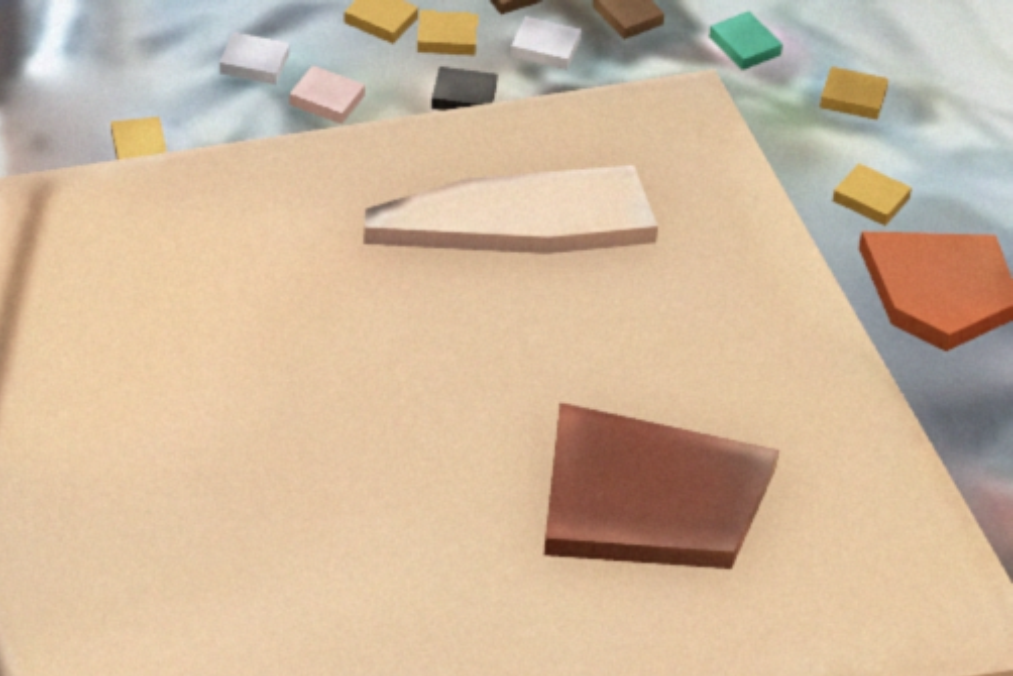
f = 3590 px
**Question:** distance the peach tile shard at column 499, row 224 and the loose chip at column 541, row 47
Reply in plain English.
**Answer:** Estimated: 0.055 m.

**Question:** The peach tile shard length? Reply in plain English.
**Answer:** around 0.049 m

